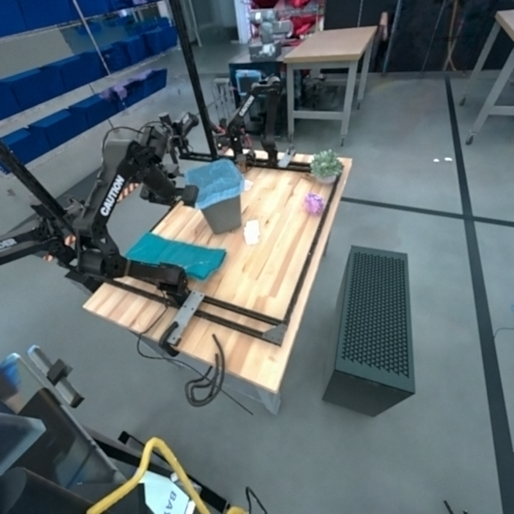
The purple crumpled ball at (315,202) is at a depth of 1.020 m.
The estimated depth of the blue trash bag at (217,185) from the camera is 0.867 m.
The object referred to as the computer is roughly 0.754 m long.
